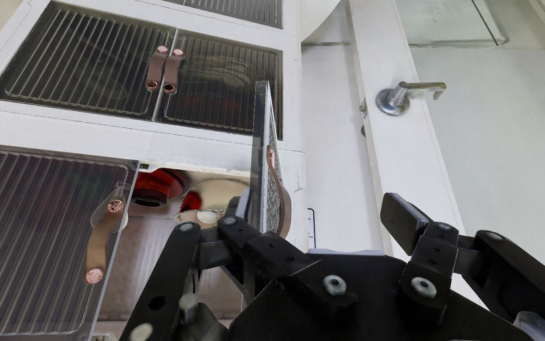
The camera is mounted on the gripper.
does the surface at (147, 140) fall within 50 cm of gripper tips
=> Yep
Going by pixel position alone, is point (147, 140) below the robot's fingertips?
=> Nope
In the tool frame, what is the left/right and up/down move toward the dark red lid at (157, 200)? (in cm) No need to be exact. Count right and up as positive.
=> (-23, -12)
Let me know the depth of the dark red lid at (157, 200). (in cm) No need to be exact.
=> 42
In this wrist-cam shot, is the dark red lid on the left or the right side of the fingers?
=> left
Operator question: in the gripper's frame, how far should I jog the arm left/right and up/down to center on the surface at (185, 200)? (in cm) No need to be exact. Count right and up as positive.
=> (-19, -12)
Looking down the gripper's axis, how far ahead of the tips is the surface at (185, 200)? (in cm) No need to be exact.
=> 25
